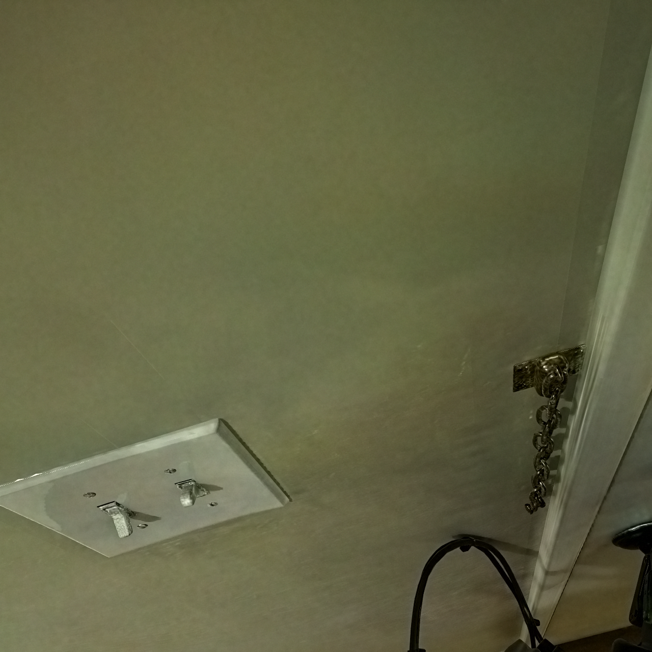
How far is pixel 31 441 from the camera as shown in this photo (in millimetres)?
281

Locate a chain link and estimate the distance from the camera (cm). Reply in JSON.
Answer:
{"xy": [535, 499], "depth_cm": 45.8}

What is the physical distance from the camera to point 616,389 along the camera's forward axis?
32.5 cm

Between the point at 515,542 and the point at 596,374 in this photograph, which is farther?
the point at 515,542

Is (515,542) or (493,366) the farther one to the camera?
(515,542)

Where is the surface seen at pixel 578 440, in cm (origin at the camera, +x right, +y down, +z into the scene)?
(15.6, 7.1, 37.9)

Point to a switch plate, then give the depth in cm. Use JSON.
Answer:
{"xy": [195, 456], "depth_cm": 31.6}

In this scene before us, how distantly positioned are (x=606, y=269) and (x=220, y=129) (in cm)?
17.5

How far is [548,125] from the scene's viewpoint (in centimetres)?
19.6

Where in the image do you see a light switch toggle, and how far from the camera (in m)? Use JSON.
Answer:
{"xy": [121, 519], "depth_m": 0.351}

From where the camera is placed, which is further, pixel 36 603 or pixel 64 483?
pixel 36 603

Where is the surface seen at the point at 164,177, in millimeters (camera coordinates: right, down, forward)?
(-48, -44, 182)

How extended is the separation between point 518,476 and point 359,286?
277mm

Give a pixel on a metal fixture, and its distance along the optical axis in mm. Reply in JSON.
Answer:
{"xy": [522, 378], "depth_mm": 326}

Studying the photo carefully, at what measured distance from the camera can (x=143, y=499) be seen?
1.144ft

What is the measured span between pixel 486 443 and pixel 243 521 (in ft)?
0.555

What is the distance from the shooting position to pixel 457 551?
586mm

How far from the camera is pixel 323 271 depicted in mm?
230

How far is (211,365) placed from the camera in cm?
26.3

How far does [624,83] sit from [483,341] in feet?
0.436

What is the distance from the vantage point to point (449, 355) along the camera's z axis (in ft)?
0.971
